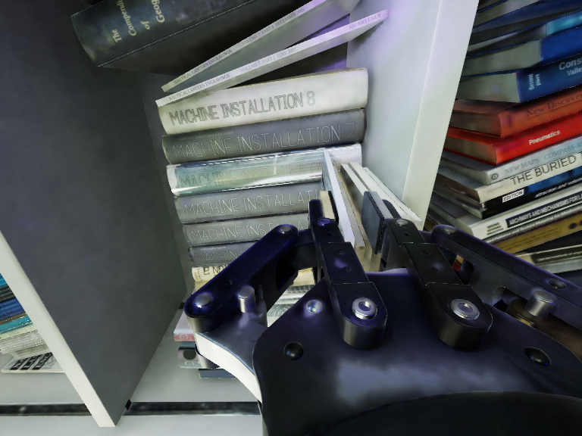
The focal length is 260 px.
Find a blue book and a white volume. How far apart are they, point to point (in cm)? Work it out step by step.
Blue book: pixel (569, 38), depth ≈ 26.2 cm
White volume: pixel (314, 94), depth ≈ 30.5 cm
Offset in the image plane ≈ 25.4 cm
Depth offset = 30.5 - 26.2 = 4.3 cm
Straight-line distance = √(offset in the image plane² + depth offset²) = √(25.4² + 4.3²) = 25.8 cm
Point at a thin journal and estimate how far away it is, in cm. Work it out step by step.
Position in the image: (205, 86)
Opposite edges: (160, 106), (387, 17)
Apparent span = √((387 - 160)² + (106 - 17)²) = 244 px
Actual span ≈ 24.7 cm
Depth = focal length × actual span / apparent span = 260 × 24.7 / 244 = 26.3 cm
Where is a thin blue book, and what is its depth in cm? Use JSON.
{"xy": [559, 20], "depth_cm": 25.9}
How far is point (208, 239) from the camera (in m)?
0.40
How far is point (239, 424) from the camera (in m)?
0.41
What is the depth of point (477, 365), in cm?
6.3
